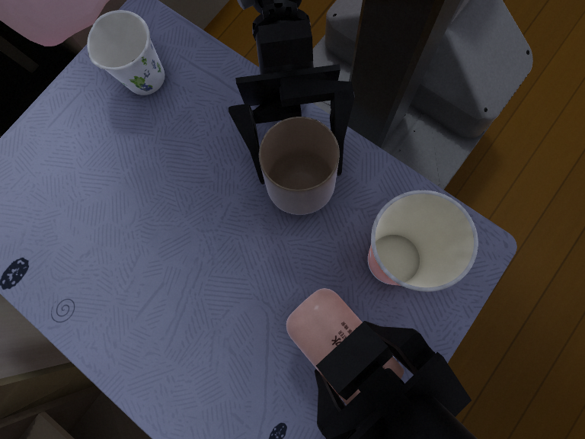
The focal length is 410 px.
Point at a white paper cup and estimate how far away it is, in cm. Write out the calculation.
Position in the image: (125, 46)
Opposite edges: (112, 75), (147, 26)
Size in the image = sqrt((147 - 112)**2 + (75 - 26)**2) = 60 px
Real size ~ 6.8 cm
Distance = focal length * real size / size in the image = 410 * 6.8 / 60 = 46.5 cm
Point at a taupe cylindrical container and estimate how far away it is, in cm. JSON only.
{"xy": [286, 149], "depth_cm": 46.0}
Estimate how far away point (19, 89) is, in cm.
113.4
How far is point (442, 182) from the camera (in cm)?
102.4
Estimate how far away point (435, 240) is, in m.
0.41
